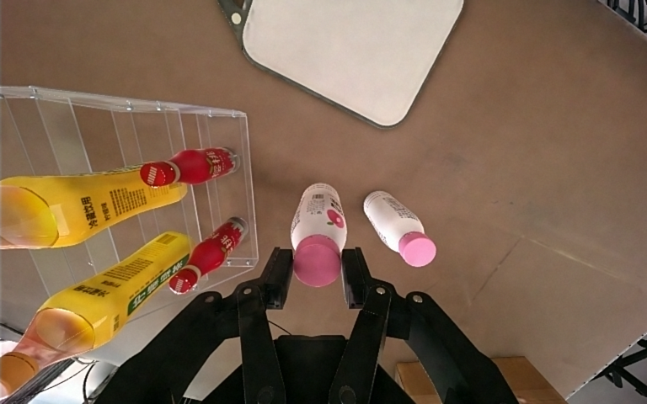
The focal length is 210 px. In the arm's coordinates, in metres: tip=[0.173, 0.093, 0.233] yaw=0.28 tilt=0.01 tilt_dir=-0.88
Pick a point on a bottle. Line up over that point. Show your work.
Bottle: at (324, 215)
Going straight down, the gripper lands at: (320, 199)
Offset right in the picture: about 0.007 m
Offset up in the picture: about 0.026 m, ignoring height (the point only appears below the landing spot because of the viewpoint)
Picture right, in the arm's axes = (cos(yaw), sin(yaw)) = (cos(0.28), sin(0.28)) = (0.961, 0.276)
Picture up, in the arm's axes = (-sin(yaw), cos(yaw)) = (-0.276, 0.961)
Move = offset right * picture right + offset up * picture up = 0.007 * (0.961, 0.276) + 0.026 * (-0.276, 0.961) = (0.000, 0.027) m
Goal = tip + move = (0.173, 0.093) + (0.000, 0.027) = (0.173, 0.120) m
Length of the move = sqrt(0.000^2 + 0.027^2) = 0.027 m
Lined up before the move (within 0.02 m)? 0.027 >= 0.02, so no
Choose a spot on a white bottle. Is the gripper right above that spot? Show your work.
White bottle: at (391, 215)
Going straight down, the gripper lands at: (320, 199)
Offset right in the picture: about 0.102 m
Offset up in the picture: about -0.007 m
Picture right, in the arm's axes = (cos(yaw), sin(yaw)) = (cos(0.28), sin(0.28)) = (0.961, 0.276)
Picture up, in the arm's axes = (-sin(yaw), cos(yaw)) = (-0.276, 0.961)
Move = offset right * picture right + offset up * picture up = 0.102 * (0.961, 0.276) + (-0.007) * (-0.276, 0.961) = (0.100, 0.021) m
Goal = tip + move = (0.173, 0.093) + (0.100, 0.021) = (0.273, 0.114) m
Length of the move = sqrt(0.100^2 + 0.021^2) = 0.102 m
Lined up (within 0.02 m)? 0.102 >= 0.02, so no
